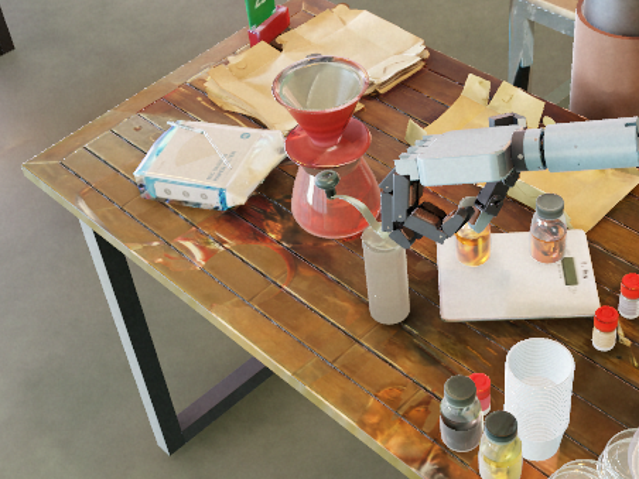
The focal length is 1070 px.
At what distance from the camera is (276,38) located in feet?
5.652

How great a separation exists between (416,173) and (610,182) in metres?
0.446

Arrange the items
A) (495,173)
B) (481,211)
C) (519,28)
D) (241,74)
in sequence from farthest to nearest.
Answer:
(519,28)
(241,74)
(481,211)
(495,173)

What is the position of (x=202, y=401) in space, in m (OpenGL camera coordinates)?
(-0.232, -0.323, -2.125)

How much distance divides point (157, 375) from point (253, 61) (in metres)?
0.616

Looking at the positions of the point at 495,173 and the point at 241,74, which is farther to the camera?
the point at 241,74

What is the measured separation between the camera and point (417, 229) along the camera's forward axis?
1109 mm

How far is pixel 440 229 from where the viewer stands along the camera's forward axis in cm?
110.8

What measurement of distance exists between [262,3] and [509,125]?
0.711m

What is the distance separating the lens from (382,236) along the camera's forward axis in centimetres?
121.7

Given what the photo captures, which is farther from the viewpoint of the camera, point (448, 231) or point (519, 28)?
point (519, 28)

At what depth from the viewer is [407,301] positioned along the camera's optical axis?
128.9 centimetres

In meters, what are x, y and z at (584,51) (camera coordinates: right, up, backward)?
(0.375, 0.266, -1.523)

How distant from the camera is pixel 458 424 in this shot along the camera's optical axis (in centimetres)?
111.6

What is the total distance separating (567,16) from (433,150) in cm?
130.2

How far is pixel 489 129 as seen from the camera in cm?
113.6

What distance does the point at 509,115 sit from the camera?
1.154 m
